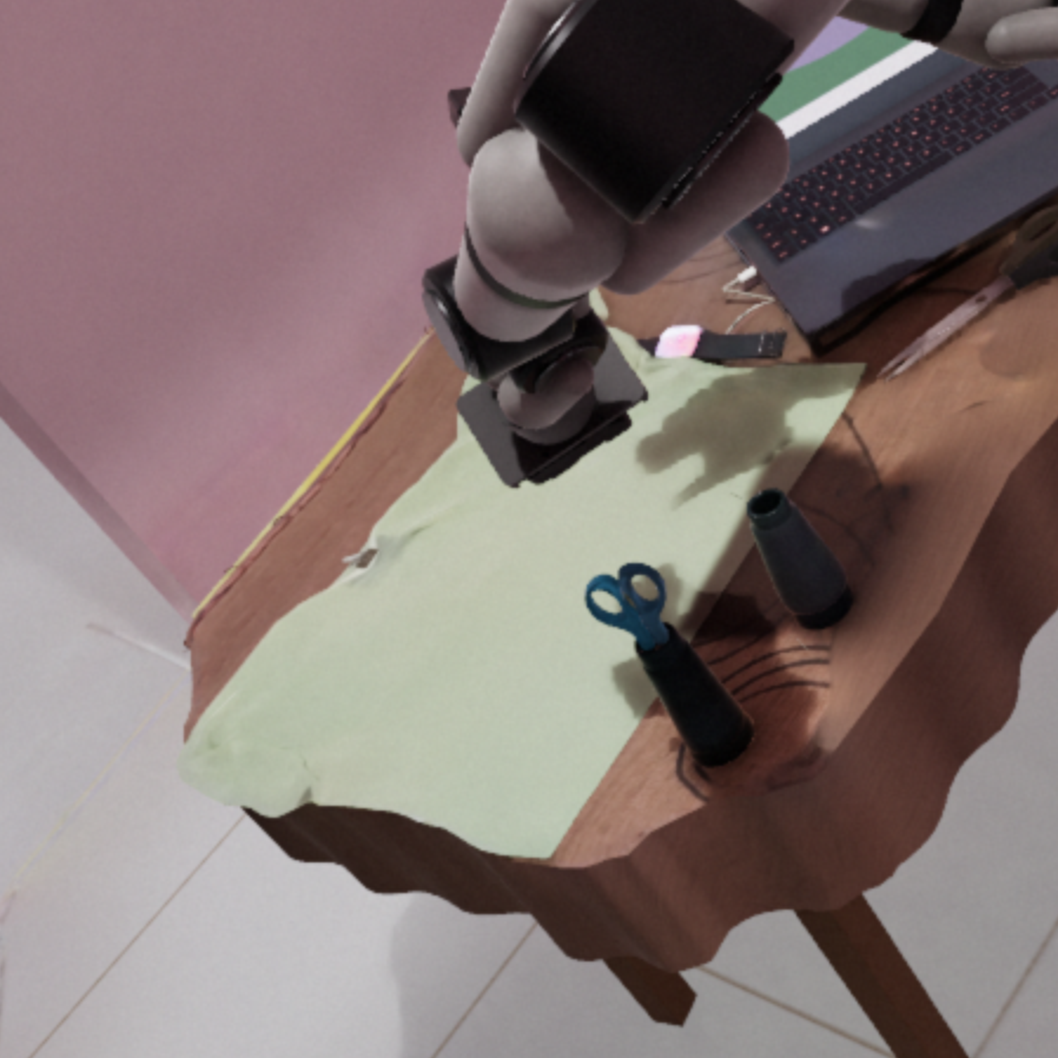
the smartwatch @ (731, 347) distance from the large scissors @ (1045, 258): 27.5 cm
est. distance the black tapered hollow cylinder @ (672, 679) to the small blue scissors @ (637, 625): 4.3 cm
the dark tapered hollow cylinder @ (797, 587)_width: 4.2 cm
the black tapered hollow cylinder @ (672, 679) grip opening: 3.9 cm
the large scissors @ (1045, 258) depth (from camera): 137.7 cm
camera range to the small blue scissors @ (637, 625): 110.2 cm
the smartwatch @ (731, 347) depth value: 148.6 cm
